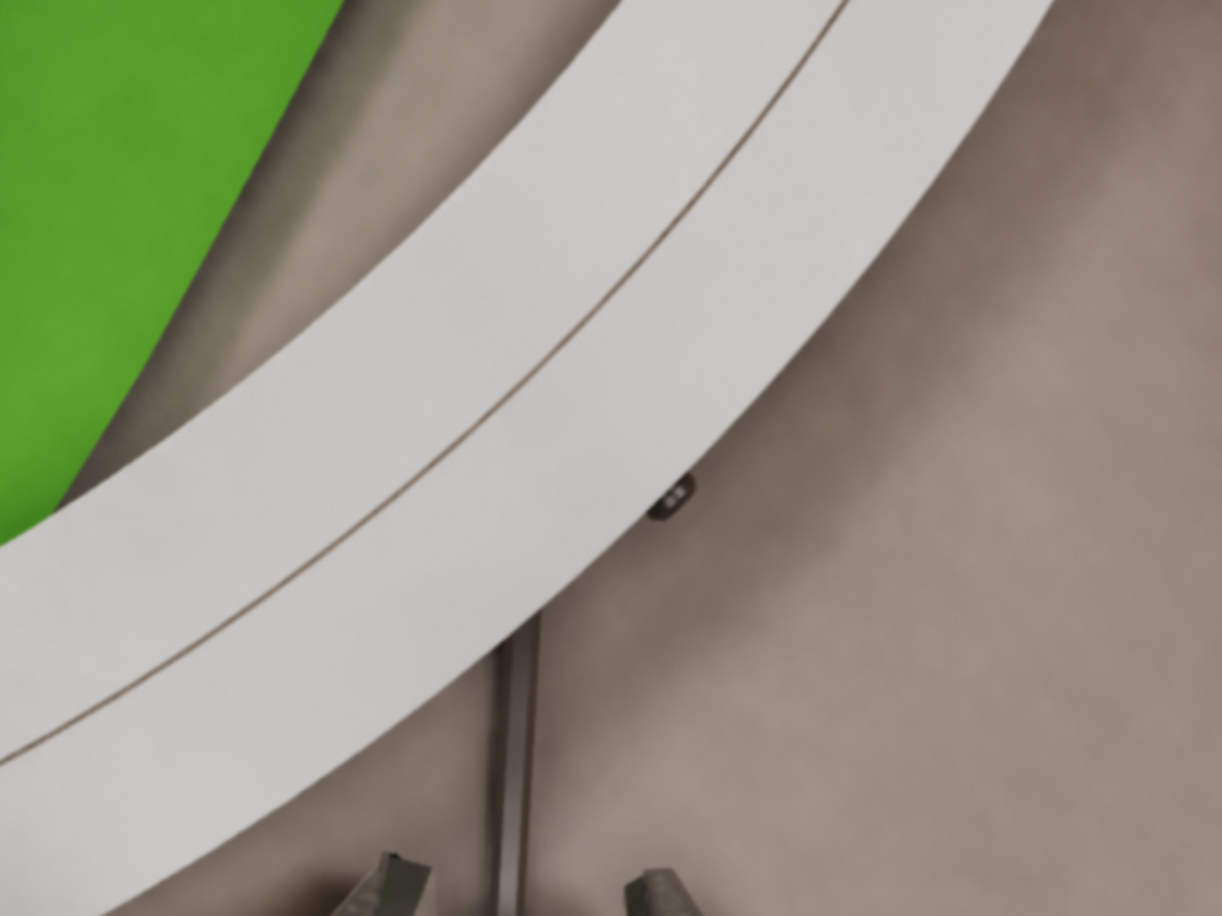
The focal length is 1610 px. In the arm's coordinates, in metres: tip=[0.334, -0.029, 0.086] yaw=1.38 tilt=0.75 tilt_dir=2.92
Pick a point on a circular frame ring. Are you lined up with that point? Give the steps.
Circular frame ring: pixel (489, 434)
Going straight down, the gripper lands at: (520, 823)
Gap right in the image ≈ -0.003 m
Gap up in the image ≈ 0.037 m
Image right, in the arm's axes = (cos(yaw), sin(yaw)) = (cos(1.38), sin(1.38)) = (0.190, 0.982)
Image up, in the arm's axes = (-sin(yaw), cos(yaw)) = (-0.982, 0.190)
Move = gap right × image right + gap up × image up = -0.003 × (0.190, 0.982) + 0.037 × (-0.982, 0.190) = (-0.037, 0.004) m
Target = tip + move = (0.334, -0.029) + (-0.037, 0.004) = (0.297, -0.025) m
Length of the move = √((-0.037)² + 0.004²) = 0.037 m
Lined up (within 0.02 m)? 0.037 ≥ 0.02, so no
